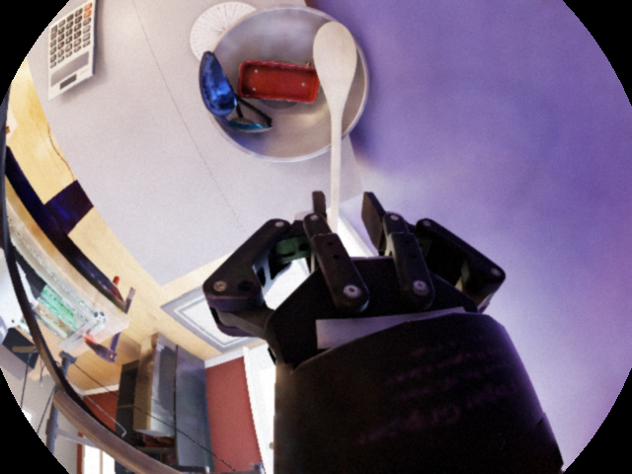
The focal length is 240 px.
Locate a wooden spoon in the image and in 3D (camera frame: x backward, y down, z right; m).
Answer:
(336, 61), at (-0.218, -0.201, 0.023)

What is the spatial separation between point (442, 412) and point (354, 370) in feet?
0.06

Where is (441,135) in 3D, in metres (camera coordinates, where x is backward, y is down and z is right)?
(-0.189, -0.097, 0.121)

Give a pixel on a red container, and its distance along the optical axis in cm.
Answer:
[260,80], 24.8 cm

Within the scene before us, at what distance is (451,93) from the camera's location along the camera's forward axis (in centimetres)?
14.6

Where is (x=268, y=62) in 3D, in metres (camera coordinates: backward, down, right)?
(-0.223, -0.208, -0.057)

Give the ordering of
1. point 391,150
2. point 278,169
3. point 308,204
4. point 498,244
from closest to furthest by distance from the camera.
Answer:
point 498,244
point 391,150
point 278,169
point 308,204

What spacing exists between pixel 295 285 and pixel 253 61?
57.25 inches

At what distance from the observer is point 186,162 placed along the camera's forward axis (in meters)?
0.30

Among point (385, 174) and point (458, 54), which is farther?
point (385, 174)

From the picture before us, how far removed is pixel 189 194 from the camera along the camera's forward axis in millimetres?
329

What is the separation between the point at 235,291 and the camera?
3.11 inches

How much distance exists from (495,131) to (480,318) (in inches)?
6.23

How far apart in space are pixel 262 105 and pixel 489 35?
0.29 metres

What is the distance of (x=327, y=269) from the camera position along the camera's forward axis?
0.09 meters

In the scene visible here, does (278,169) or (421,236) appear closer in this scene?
(421,236)

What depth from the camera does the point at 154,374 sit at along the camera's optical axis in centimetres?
117.3

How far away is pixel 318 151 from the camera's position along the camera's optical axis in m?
0.28

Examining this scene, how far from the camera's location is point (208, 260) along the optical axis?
0.40 metres
